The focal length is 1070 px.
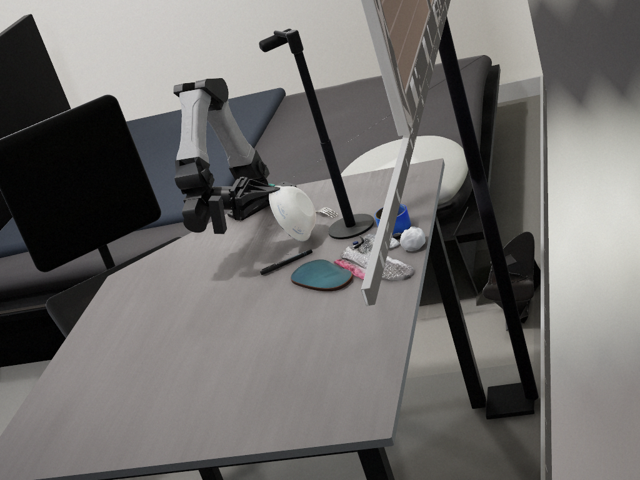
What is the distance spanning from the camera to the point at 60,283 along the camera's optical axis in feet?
13.272

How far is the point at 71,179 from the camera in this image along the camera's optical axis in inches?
131.76

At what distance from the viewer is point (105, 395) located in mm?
2284

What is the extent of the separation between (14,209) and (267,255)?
1.040m

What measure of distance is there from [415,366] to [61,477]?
1549 mm

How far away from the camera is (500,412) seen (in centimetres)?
303.7

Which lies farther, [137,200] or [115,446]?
[137,200]

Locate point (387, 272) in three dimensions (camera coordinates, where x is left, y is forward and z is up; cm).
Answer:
(-15.1, 239.0, -7.2)

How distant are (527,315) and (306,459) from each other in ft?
2.813

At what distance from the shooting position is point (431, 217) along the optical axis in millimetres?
2586

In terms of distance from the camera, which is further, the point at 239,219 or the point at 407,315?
the point at 239,219

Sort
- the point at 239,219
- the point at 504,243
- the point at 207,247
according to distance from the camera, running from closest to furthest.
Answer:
1. the point at 239,219
2. the point at 207,247
3. the point at 504,243

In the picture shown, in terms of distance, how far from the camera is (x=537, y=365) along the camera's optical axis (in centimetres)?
320.7

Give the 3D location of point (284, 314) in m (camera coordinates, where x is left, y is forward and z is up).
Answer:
(0.078, 2.374, -0.164)

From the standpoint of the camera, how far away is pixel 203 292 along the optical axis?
258.1 centimetres

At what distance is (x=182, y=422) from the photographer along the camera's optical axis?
6.909 ft

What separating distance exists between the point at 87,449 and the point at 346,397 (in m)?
0.532
